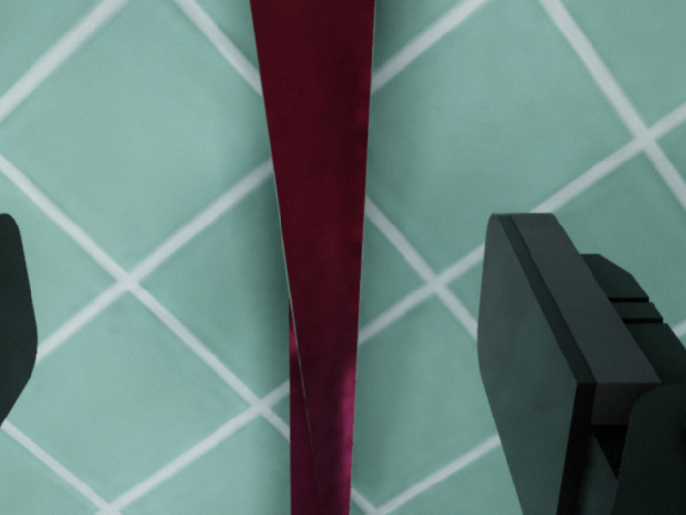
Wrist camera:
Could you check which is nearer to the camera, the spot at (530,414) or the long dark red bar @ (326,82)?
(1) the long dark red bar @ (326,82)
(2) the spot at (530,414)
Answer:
(2) the spot at (530,414)
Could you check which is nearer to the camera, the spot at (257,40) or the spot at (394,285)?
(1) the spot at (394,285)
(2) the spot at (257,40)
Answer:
(2) the spot at (257,40)
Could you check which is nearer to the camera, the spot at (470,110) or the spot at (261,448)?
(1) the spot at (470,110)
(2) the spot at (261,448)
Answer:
(1) the spot at (470,110)
